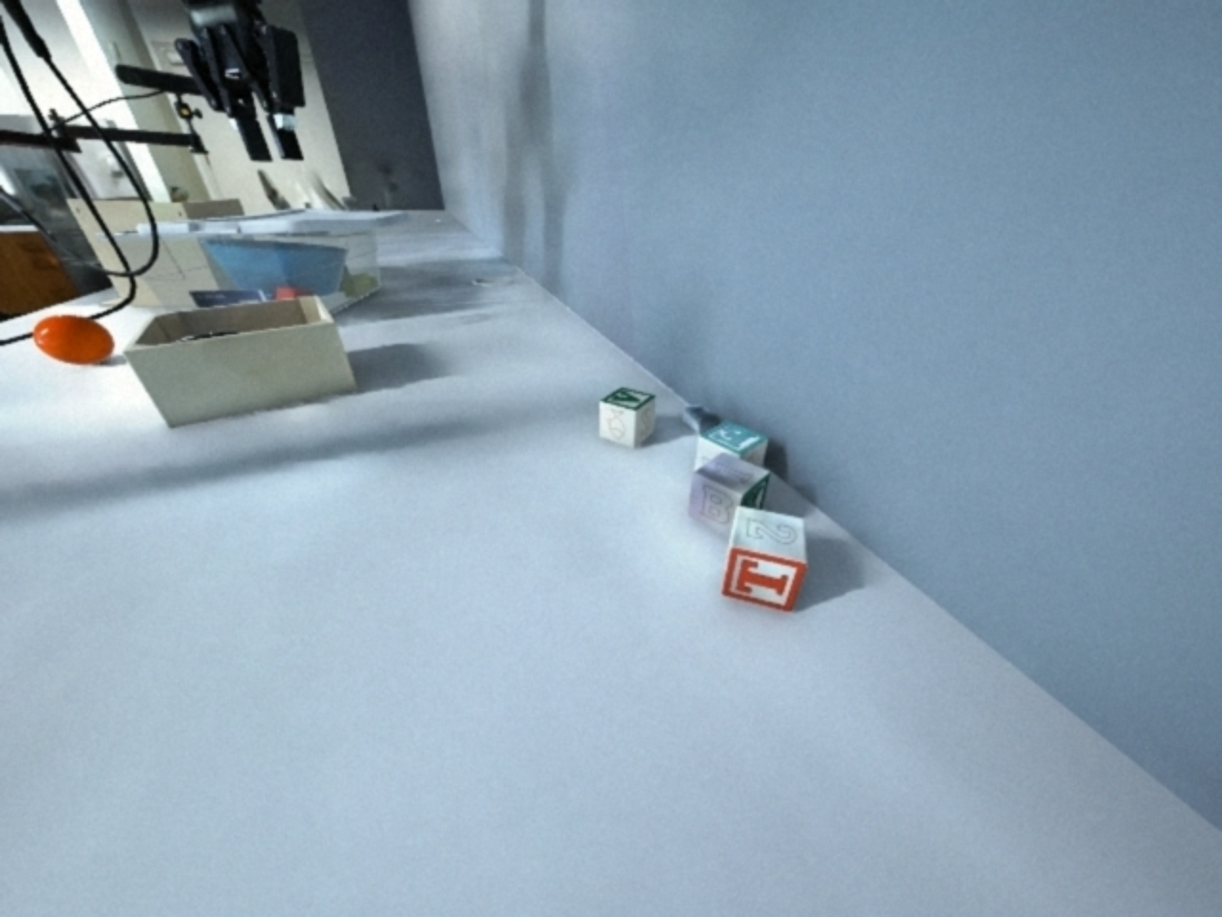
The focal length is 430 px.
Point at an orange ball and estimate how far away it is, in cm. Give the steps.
Position in the image: (54, 337)
Edges: (73, 315), (73, 364)
Size in pixels = 364 - 315 = 49 px
True size ≈ 4.9 cm
Distance from the camera = focal length × true size / size in pixels = 430 × 4.9 / 49 = 43.0 cm
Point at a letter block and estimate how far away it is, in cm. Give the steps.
Position in the image: (617, 425)
Edges: (599, 417), (654, 417)
Size in pixels = 654 - 599 = 55 px
True size ≈ 4.0 cm
Distance from the camera = focal length × true size / size in pixels = 430 × 4.0 / 55 = 31.3 cm
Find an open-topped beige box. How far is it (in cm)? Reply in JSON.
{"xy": [182, 375], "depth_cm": 32.0}
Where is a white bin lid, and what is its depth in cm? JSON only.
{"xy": [210, 226], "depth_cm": 50.6}
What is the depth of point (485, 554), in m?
0.216
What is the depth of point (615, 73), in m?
0.376
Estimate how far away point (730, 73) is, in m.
0.247
